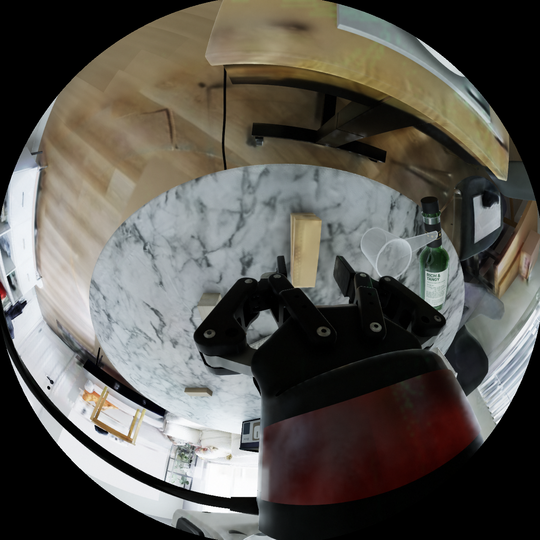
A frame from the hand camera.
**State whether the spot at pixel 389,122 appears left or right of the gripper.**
right

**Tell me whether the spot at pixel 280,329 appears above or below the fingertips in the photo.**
below

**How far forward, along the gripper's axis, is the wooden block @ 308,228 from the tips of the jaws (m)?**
~0.016 m

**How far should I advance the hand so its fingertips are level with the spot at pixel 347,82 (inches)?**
~4.6 in

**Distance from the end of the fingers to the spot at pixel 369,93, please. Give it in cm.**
~29.4 cm

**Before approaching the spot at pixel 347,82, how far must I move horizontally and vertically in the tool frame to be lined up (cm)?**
right by 7.4 cm, up by 24.1 cm

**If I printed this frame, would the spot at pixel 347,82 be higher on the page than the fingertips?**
yes

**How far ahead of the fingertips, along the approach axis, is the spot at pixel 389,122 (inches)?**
~7.8 in

